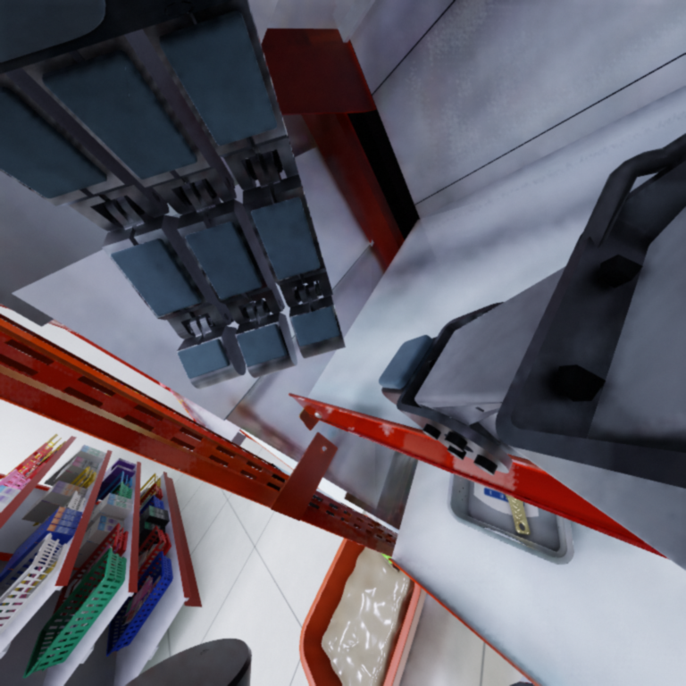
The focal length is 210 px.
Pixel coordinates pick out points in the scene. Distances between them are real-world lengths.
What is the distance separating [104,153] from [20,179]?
2.5 cm

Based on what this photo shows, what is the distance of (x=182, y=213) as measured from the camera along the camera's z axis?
9.7cm

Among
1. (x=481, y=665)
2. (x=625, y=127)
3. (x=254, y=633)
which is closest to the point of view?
(x=625, y=127)

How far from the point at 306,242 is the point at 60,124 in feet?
0.251

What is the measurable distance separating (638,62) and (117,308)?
2.145ft

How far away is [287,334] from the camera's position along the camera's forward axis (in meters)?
0.121

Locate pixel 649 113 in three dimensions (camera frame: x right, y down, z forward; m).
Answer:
(0.371, -0.277, 0.252)

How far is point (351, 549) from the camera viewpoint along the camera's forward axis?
0.906 meters

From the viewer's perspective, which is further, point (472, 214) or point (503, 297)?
point (472, 214)

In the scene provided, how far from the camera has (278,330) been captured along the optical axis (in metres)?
0.110

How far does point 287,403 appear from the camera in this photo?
0.318 meters

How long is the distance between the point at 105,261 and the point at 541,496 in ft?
1.196

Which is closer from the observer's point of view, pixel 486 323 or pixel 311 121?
pixel 486 323

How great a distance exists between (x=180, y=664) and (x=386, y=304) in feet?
1.143

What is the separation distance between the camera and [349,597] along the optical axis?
0.809m

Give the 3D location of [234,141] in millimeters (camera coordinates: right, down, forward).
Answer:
(-39, -72, 74)

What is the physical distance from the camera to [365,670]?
2.171ft

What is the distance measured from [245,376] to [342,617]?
1.109 m

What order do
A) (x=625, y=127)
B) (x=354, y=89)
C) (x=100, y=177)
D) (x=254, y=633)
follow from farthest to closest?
(x=254, y=633) → (x=354, y=89) → (x=625, y=127) → (x=100, y=177)

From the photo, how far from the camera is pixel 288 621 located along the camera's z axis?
98.3 cm

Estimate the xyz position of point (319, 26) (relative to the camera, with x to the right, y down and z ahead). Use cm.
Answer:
(-3.4, -45.5, 29.9)

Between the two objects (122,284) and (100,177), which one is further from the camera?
(122,284)

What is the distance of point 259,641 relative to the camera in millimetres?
992
